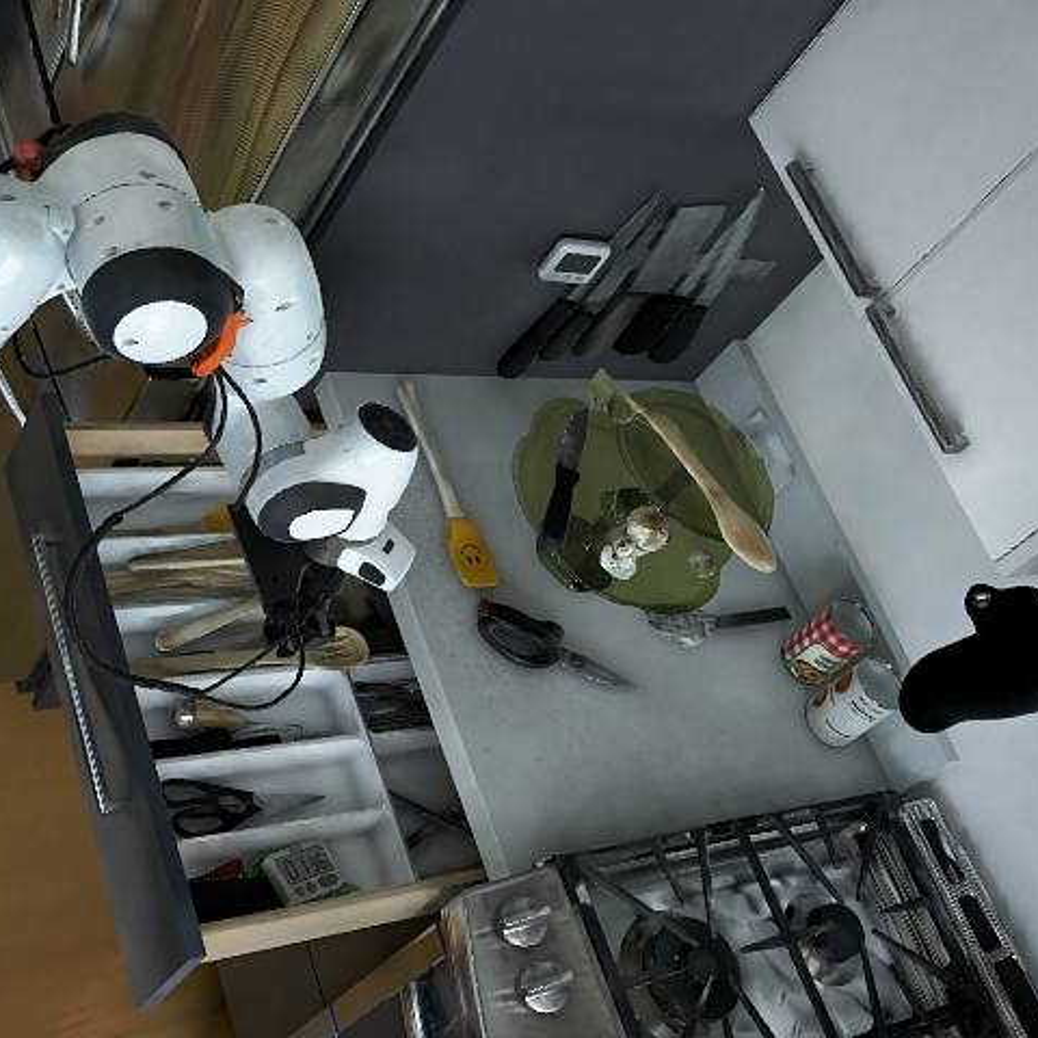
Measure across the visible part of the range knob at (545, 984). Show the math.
True size: about 5.2 cm
Endpoints: (536, 1012), (553, 962)
Apparent size = sqrt((553 - 536)^2 + (1012 - 962)^2) = 53 px
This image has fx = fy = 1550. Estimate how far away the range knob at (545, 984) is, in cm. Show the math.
Depth = focal length * true size / apparent size = 1550 * 5.2 / 53 = 152.1 cm
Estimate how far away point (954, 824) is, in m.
1.981
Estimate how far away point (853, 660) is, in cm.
207.7
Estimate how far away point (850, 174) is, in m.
1.658
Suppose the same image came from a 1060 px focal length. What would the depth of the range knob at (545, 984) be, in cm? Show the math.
Depth = focal length * true size / apparent size = 1060 * 5.2 / 53 = 104.0 cm
